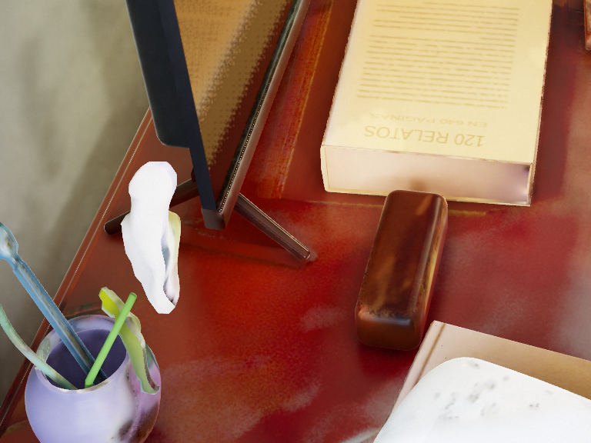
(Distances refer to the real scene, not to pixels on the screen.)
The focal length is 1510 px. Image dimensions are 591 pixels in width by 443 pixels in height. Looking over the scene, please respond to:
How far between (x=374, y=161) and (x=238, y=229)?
0.114 meters

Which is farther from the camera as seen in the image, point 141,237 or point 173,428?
point 173,428

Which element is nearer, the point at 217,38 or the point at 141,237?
the point at 141,237

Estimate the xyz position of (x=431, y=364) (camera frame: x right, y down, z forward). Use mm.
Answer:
(82, 87, 916)

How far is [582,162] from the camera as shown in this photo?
114.2 cm

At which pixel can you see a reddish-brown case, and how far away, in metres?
(412, 234), 1.056 metres

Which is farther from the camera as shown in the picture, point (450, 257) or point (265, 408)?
point (450, 257)

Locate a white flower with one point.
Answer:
[155,189]

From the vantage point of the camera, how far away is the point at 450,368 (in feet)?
2.804

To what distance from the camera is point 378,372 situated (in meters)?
1.026

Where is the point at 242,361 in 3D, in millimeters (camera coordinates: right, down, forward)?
(-37, 97, 1043)

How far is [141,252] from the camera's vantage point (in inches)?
33.92

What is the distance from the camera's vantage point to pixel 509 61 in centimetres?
115.8

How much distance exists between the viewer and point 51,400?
936 millimetres

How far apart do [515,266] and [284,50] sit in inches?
9.73

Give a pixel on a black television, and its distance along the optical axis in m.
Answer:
(194, 71), 0.964 m

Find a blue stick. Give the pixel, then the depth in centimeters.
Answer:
(7, 241), 94.5 centimeters

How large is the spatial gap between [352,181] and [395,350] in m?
0.156

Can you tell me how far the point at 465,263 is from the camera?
1085 millimetres

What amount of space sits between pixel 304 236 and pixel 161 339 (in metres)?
0.135

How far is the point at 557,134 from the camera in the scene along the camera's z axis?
1.164 meters
